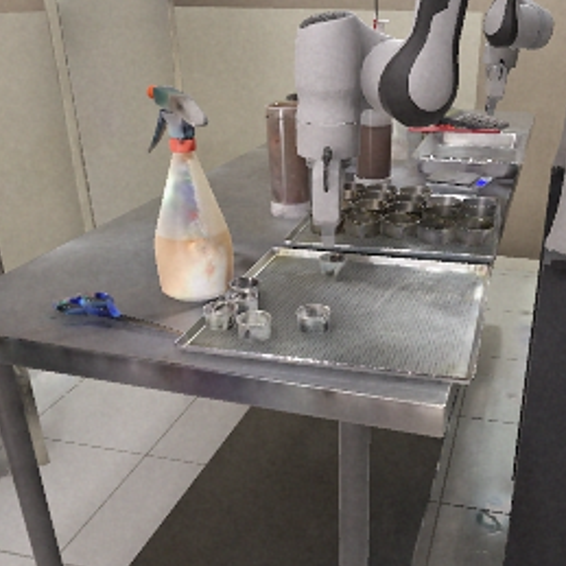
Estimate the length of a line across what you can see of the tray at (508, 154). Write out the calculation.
Actual size ≈ 28.2 cm
Opposite edges: (413, 153), (523, 156)
Size in pixels = sqrt((523 - 413)^2 + (156 - 153)^2) = 110 px
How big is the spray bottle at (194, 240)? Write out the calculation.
Actual size ≈ 19.7 cm
Opposite edges: (194, 151), (194, 301)
Size in pixels = 301 - 151 = 150 px
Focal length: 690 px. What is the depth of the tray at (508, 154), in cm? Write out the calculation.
Depth = focal length * actual size / size in pixels = 690 * 28.2 / 110 = 176.9 cm
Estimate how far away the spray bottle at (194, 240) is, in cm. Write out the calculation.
Depth = focal length * actual size / size in pixels = 690 * 19.7 / 150 = 90.6 cm
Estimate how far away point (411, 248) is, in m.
1.141
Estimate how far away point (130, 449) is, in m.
2.157
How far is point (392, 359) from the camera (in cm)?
79.6
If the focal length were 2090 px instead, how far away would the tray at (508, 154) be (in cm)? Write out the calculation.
Depth = focal length * actual size / size in pixels = 2090 * 28.2 / 110 = 535.8 cm
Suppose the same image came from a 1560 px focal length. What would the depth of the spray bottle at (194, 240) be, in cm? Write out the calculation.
Depth = focal length * actual size / size in pixels = 1560 * 19.7 / 150 = 204.9 cm
